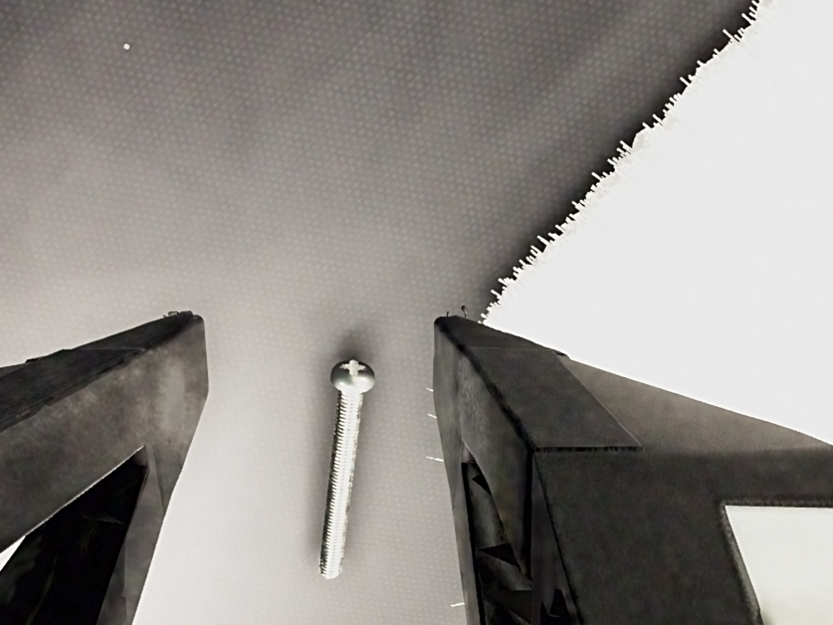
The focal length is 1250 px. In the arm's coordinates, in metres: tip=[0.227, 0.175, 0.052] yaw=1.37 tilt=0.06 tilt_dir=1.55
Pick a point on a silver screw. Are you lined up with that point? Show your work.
Silver screw: at (331, 556)
Going straight down, the gripper lands at: (318, 250)
Offset right in the picture ≈ 0.001 m
Offset up in the picture ≈ -0.055 m
Picture right, in the arm's axes = (cos(yaw), sin(yaw)) = (cos(1.37), sin(1.37)) = (0.199, 0.980)
Picture up, in the arm's axes = (-sin(yaw), cos(yaw)) = (-0.980, 0.199)
Move = offset right × picture right + offset up × picture up = 0.001 × (0.199, 0.980) + (-0.055) × (-0.980, 0.199) = (0.054, -0.010) m
Goal = tip + move = (0.227, 0.175) + (0.054, -0.010) = (0.281, 0.165) m
Length of the move = √(0.054² + (-0.010)²) = 0.055 m
Lined up (within 0.02 m)? 0.055 ≥ 0.02, so no
